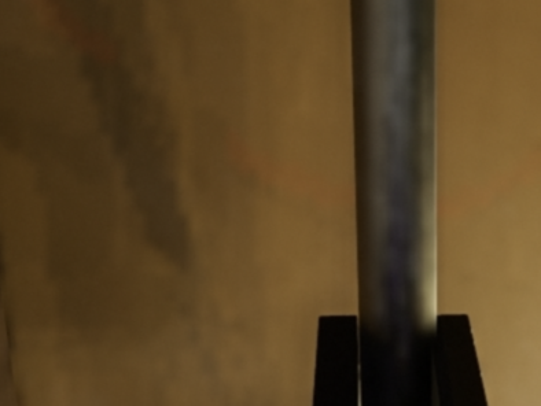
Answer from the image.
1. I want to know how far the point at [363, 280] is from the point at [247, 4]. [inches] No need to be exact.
2 in
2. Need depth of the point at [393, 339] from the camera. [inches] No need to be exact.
6 in
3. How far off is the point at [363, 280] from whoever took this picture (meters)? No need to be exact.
0.15 m
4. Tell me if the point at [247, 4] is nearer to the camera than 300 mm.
yes
